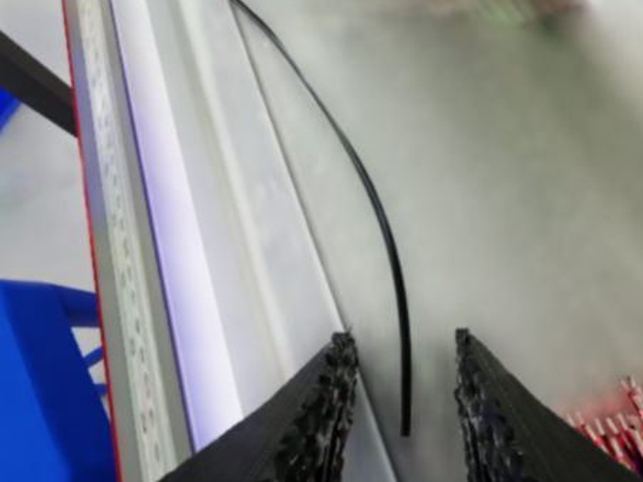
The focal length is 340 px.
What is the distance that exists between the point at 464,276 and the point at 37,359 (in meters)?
0.48

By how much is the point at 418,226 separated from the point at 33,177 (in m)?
1.29

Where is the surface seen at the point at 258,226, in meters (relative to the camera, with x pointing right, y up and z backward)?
(-0.018, 0.005, -0.126)

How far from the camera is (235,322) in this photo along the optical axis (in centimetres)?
11.7

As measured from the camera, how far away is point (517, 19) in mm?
129

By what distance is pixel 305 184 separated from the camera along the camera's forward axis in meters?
0.13

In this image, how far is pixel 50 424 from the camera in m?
0.42

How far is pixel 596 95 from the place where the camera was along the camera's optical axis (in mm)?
109

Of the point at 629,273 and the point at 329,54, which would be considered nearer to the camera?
the point at 629,273

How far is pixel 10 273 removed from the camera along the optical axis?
3.453ft

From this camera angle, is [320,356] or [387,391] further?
[387,391]

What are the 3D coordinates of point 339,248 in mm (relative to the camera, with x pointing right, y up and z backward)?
(9, -2, -117)

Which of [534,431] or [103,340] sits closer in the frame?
[534,431]

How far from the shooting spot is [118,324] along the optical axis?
0.16m

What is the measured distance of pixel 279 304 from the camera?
4.54 inches

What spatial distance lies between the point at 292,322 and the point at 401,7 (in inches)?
5.63

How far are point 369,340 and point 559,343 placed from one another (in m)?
0.06

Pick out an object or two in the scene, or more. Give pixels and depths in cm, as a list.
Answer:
- cable (373,198): 11.6 cm
